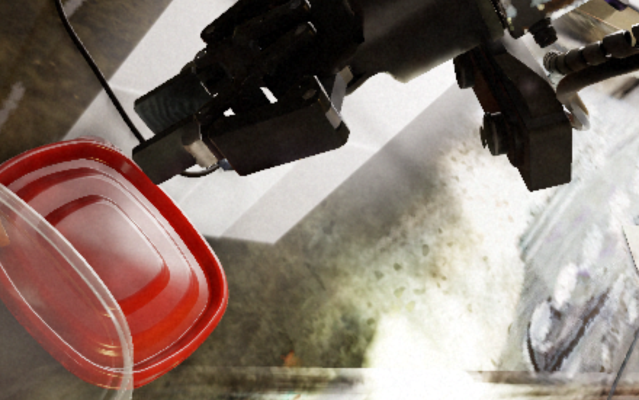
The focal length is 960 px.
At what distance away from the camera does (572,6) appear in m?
0.43

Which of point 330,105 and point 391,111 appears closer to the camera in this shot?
point 330,105

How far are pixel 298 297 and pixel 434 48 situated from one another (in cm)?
29.1

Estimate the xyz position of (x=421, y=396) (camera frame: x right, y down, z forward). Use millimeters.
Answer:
(78, 149, 722)

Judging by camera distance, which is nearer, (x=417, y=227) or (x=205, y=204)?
(x=205, y=204)

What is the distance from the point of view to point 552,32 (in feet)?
1.42

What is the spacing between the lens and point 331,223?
76.3 centimetres

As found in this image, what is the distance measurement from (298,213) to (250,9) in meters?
0.26

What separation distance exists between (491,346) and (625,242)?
1.276ft

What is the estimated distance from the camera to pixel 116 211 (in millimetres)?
598

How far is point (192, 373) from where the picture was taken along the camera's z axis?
57.5 cm

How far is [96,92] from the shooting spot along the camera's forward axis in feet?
2.19

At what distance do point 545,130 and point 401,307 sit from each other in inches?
13.36

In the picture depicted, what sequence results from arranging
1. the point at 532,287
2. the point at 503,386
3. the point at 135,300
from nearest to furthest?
the point at 135,300
the point at 503,386
the point at 532,287

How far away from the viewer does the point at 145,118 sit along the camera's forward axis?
0.50m

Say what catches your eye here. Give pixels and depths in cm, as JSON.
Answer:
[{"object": "black power cable", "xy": [111, 93], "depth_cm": 67.0}]

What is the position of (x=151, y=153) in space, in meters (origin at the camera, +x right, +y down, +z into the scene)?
(-0.081, -0.022, 0.458)

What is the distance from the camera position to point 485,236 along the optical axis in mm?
918
